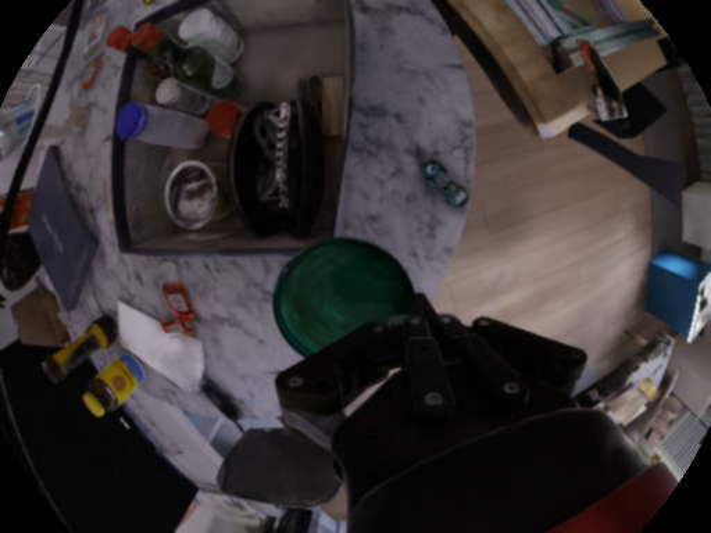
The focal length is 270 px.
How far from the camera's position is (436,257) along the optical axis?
0.344 metres

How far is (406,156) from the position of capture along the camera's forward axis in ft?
1.015

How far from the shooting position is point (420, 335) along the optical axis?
0.356 ft

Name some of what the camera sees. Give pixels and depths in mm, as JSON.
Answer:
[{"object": "green bottle", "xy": [190, 74], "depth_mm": 195}, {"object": "blue-grey flat box", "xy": [64, 226], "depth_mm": 326}, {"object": "white paper", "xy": [167, 353], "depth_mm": 408}, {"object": "yellow black cylinder", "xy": [85, 344], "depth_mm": 316}]

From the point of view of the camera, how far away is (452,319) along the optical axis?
121mm

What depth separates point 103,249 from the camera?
36.2 centimetres

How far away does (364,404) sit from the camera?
75mm

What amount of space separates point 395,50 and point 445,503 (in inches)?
15.70

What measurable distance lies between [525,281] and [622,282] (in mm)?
869

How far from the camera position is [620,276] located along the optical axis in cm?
108.4

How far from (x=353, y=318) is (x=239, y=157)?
0.230 meters

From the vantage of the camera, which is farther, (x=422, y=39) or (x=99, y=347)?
(x=99, y=347)

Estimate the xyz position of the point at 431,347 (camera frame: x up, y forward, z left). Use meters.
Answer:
(-0.030, 0.092, -0.028)

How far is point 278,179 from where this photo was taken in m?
0.285

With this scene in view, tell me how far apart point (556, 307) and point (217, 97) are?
63.01 inches

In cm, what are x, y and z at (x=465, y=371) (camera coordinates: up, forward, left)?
(-3.8, 8.7, -4.0)

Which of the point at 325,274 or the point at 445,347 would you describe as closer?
the point at 445,347

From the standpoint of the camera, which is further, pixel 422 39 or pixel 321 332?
pixel 422 39
